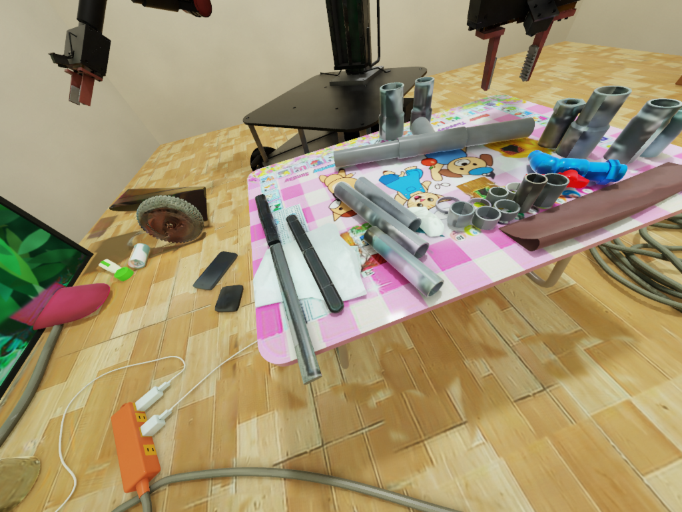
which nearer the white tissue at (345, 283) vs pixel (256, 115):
The white tissue at (345, 283)
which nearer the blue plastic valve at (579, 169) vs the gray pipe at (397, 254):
The gray pipe
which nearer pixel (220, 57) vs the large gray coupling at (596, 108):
The large gray coupling at (596, 108)
